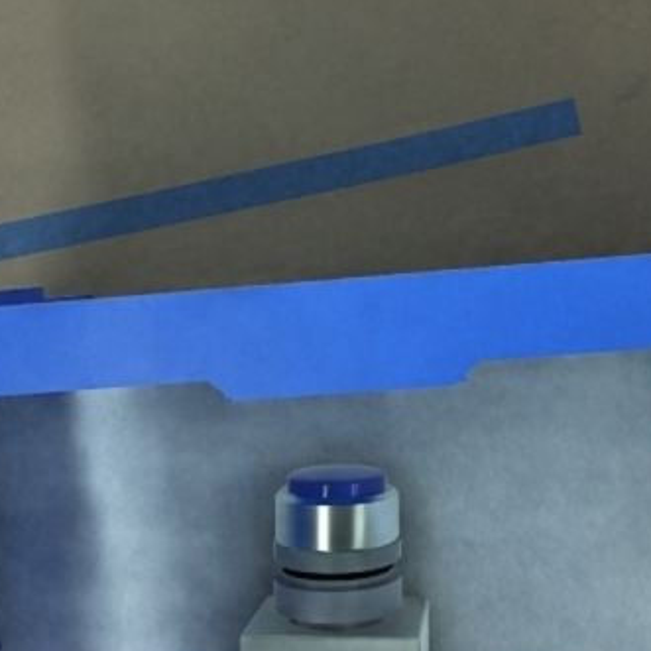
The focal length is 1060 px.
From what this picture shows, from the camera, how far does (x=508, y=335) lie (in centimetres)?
14.0

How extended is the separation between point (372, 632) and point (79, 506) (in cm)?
8.1

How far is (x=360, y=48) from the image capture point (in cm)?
28.1

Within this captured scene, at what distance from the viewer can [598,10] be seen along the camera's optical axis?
0.27 m

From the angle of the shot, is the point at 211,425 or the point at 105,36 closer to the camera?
the point at 211,425

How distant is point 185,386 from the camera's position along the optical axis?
0.26 meters

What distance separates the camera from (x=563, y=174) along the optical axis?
27.5 centimetres

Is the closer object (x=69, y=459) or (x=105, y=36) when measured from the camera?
(x=69, y=459)

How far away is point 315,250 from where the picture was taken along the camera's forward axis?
286 millimetres

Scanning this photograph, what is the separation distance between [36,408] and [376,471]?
0.09 m

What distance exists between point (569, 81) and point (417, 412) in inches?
3.83

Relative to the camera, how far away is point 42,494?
266mm

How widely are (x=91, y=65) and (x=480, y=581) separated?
0.559 feet

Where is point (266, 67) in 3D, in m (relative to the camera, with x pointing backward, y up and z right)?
(-0.285, 0.070, -0.016)

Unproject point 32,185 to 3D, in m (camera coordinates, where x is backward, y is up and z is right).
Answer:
(-0.297, 0.039, -0.081)

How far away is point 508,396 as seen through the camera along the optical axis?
0.811 feet

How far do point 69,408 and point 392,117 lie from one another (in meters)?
0.11

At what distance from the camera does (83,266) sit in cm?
29.7

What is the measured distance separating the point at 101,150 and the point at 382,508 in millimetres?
130

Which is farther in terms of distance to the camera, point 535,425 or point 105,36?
point 105,36

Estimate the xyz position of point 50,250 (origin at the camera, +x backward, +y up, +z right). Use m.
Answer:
(-0.298, 0.021, -0.076)
